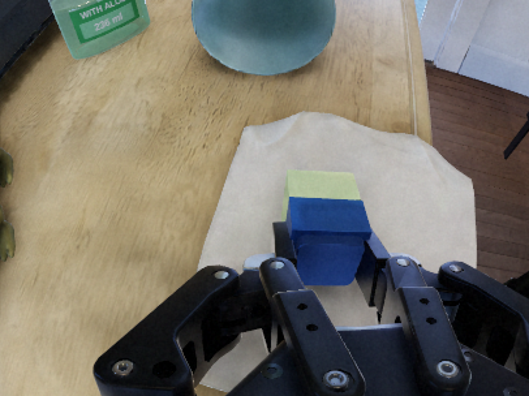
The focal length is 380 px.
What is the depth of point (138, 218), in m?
0.196
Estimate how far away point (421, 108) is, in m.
0.240
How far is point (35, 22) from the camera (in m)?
0.239
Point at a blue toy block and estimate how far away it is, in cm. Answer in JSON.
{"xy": [328, 223], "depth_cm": 14.6}
